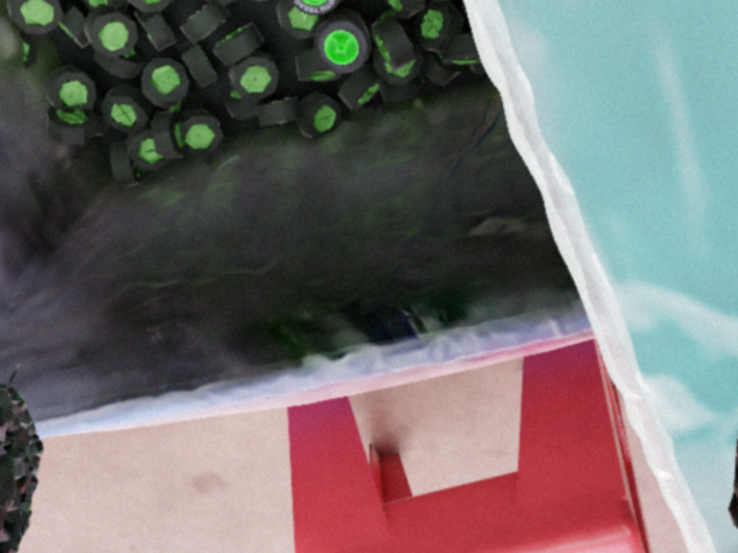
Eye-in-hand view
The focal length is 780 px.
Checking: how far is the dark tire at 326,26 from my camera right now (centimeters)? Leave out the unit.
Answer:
69.3
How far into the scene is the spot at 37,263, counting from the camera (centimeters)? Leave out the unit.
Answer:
71.3
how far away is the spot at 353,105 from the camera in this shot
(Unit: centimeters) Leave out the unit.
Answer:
78.9
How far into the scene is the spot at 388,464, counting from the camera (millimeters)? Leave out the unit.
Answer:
1146
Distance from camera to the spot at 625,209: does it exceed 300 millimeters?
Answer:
No.
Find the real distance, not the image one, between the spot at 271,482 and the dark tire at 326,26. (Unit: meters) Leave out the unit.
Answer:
0.745
